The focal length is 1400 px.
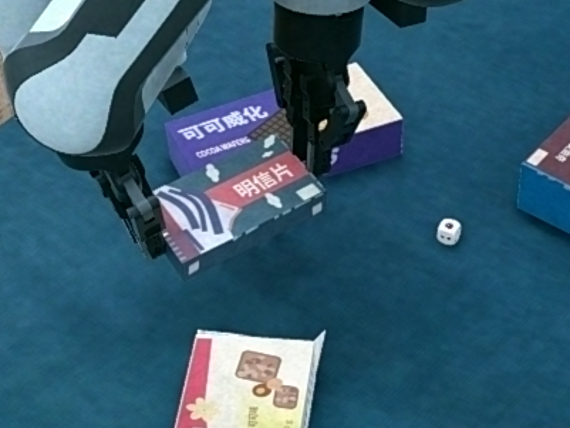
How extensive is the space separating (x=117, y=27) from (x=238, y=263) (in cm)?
49.4

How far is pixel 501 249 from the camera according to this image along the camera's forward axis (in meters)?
1.311

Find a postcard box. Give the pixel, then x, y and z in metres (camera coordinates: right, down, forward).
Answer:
(263, 194), at (-0.019, -0.017, 1.226)

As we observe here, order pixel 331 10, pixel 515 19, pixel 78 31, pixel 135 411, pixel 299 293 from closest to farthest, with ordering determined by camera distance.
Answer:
pixel 78 31 → pixel 331 10 → pixel 135 411 → pixel 299 293 → pixel 515 19

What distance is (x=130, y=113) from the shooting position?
2.980ft

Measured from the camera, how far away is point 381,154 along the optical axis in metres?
1.401

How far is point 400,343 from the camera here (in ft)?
4.055

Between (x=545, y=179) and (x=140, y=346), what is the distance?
0.402 meters

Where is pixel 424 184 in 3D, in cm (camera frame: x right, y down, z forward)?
(13.7, -2.9, 138.0)

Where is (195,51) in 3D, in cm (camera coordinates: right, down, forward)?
(-10.0, -18.0, 155.3)

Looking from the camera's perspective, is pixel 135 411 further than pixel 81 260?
No

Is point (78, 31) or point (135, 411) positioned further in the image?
point (135, 411)

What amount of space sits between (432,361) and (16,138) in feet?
1.716

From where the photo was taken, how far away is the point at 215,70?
1.528m

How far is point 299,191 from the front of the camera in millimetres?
1224

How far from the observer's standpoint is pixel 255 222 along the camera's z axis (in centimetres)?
120.2

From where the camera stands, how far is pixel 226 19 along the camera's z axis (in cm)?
159.3

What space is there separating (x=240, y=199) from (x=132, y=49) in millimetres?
376
